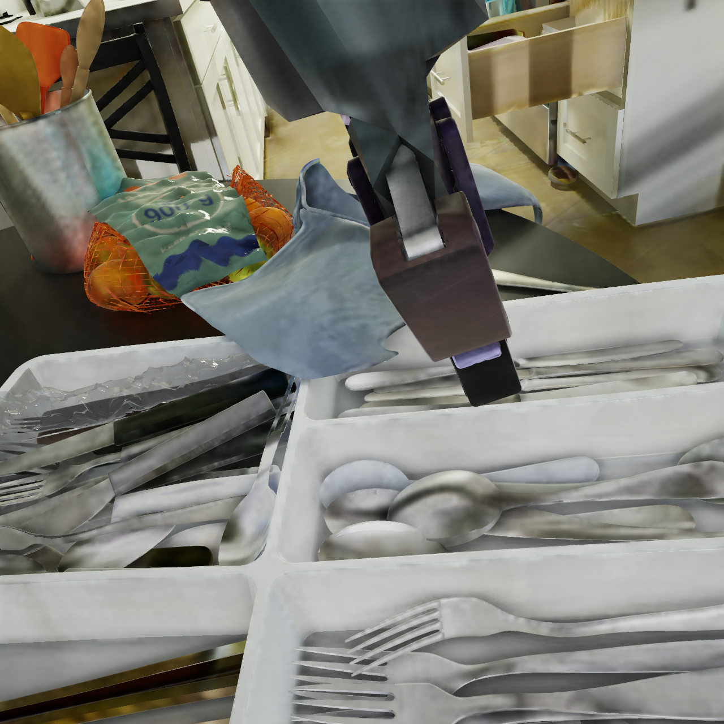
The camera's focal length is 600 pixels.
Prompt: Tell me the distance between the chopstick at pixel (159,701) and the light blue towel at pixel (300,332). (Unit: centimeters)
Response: 21.8

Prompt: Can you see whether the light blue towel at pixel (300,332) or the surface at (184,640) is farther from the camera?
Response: light blue towel at pixel (300,332)

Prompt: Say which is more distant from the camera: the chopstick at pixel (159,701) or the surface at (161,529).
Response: surface at (161,529)

